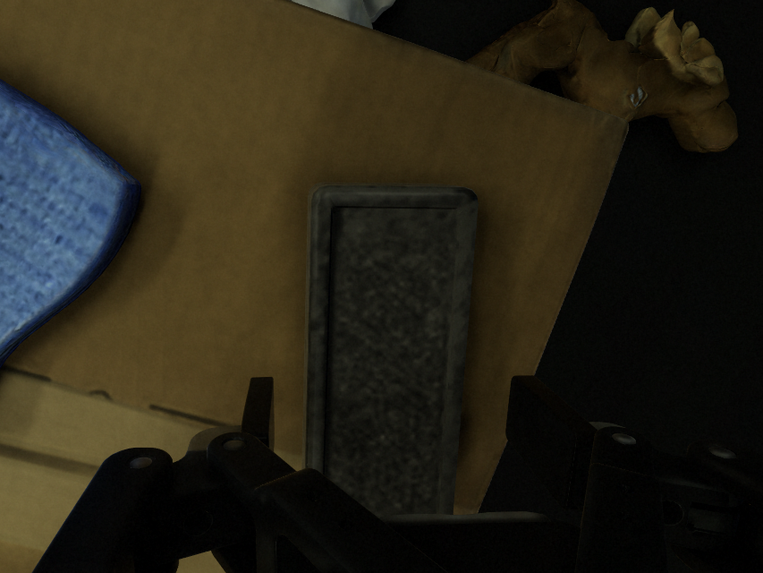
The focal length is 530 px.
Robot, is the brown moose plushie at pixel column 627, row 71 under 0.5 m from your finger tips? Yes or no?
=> yes
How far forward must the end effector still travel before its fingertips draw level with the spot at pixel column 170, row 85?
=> 0.029 m
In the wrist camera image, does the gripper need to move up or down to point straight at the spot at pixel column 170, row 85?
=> up
